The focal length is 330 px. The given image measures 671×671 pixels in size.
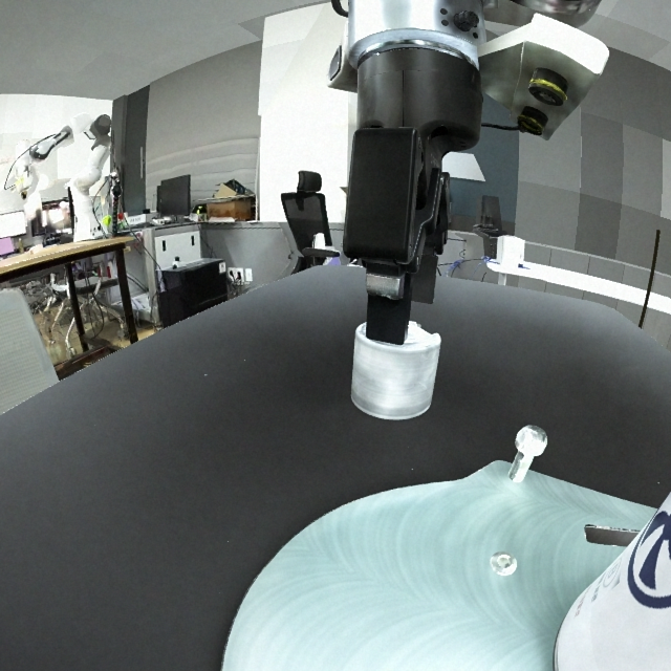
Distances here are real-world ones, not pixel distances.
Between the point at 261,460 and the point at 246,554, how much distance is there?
6.1 cm

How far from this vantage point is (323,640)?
0.220 feet

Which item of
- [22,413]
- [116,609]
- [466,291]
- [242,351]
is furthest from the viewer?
[466,291]

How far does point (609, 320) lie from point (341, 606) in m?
0.622

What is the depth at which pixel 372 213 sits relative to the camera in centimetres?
12.5

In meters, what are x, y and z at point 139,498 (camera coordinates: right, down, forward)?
(-0.100, 0.083, 0.133)

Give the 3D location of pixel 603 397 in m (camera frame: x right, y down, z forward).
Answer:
(0.240, 0.056, 0.223)

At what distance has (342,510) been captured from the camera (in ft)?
0.385

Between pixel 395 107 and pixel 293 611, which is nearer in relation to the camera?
pixel 293 611

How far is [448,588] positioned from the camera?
82 millimetres

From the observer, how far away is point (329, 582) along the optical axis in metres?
0.087

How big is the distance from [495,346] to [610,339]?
226 mm

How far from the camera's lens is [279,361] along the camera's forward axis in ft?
0.942

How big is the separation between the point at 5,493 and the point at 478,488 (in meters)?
0.257

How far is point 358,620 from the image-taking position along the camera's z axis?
0.074 meters

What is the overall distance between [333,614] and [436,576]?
1.46 inches

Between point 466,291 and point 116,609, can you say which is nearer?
point 116,609

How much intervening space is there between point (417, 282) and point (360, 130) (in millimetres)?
141

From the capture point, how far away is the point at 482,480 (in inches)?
5.07

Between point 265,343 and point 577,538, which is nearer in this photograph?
point 577,538

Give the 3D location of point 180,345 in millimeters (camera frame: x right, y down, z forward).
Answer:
(-158, 10, 311)

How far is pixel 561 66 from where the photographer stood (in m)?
0.088

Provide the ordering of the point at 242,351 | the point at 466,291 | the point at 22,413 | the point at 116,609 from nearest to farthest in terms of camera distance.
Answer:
the point at 116,609 < the point at 22,413 < the point at 242,351 < the point at 466,291
